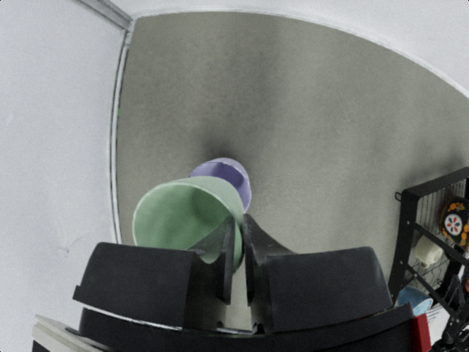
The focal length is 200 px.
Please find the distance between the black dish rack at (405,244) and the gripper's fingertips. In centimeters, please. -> 37.7
